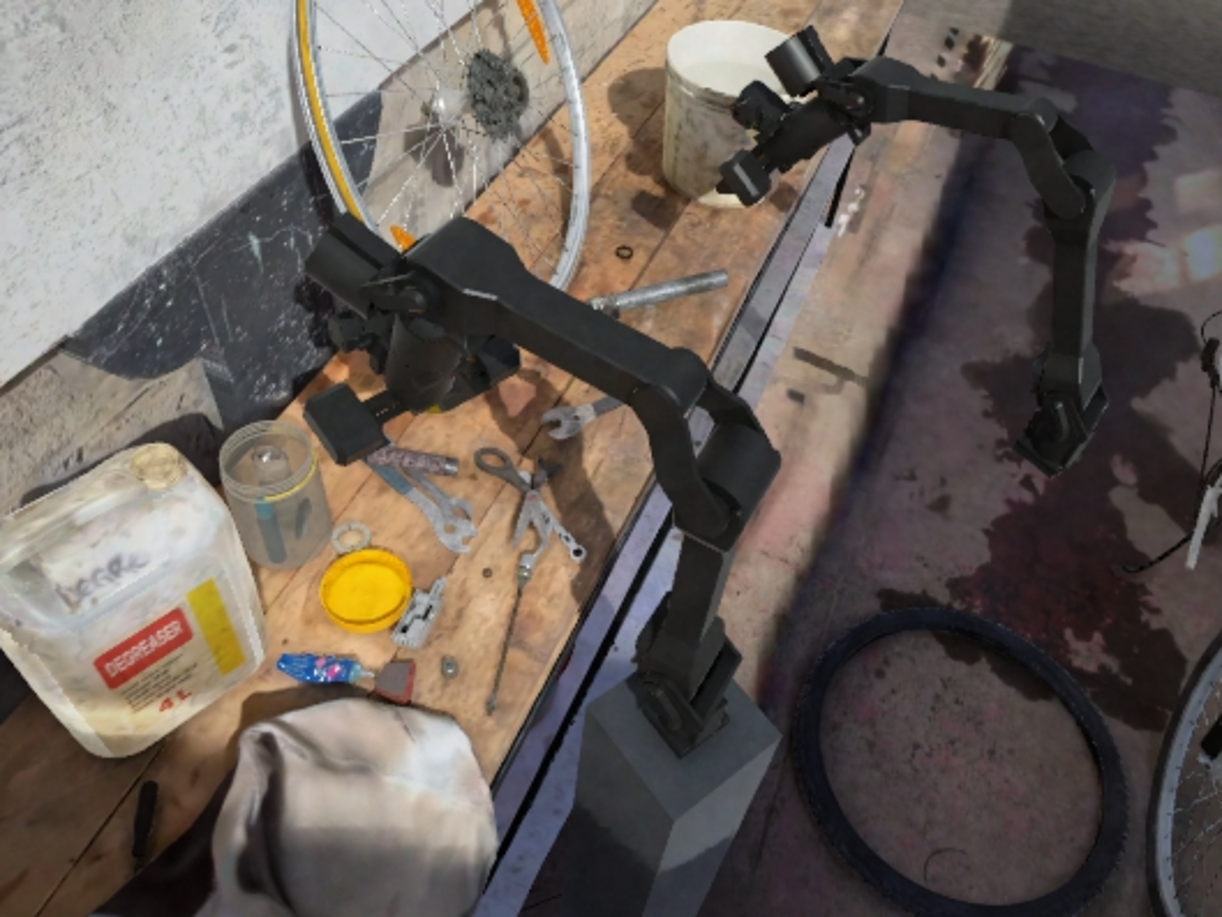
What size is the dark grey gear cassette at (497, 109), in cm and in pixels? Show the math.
True span: about 9.7 cm
Endpoints: (497, 56), (497, 140)
Apparent span = 140 - 56 = 84 px
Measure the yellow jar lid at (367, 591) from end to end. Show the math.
True span: about 9.3 cm
Endpoints: (319, 591), (411, 591)
Apparent span = 411 - 319 = 92 px
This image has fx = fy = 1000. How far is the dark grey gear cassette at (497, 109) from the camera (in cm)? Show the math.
Depth = focal length * true span / apparent span = 1000 * 9.7 / 84 = 115.5 cm
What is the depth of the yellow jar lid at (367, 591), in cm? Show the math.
Depth = focal length * true span / apparent span = 1000 * 9.3 / 92 = 101.1 cm
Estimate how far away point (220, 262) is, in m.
1.095
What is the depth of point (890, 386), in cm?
269.3
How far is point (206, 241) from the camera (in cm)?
106.3
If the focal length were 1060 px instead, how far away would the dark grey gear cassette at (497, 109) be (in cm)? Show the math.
Depth = focal length * true span / apparent span = 1060 * 9.7 / 84 = 122.4 cm
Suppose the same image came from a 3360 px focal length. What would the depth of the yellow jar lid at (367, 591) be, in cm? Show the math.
Depth = focal length * true span / apparent span = 3360 * 9.3 / 92 = 339.7 cm
